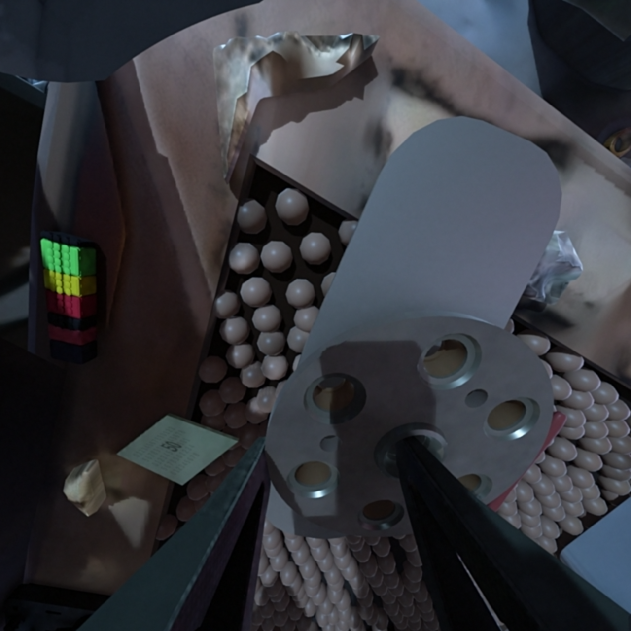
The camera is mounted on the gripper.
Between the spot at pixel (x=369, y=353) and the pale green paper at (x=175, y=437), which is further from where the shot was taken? The more distant is the pale green paper at (x=175, y=437).
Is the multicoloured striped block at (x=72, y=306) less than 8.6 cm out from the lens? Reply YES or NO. NO
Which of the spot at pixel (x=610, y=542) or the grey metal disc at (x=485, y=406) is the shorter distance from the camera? The grey metal disc at (x=485, y=406) is the nearer one.
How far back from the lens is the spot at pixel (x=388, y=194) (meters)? 0.089 m from the camera.
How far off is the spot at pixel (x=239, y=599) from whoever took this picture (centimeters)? Somewhere near 6.0 cm.
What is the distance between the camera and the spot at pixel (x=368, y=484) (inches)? Looks like 3.6 in.
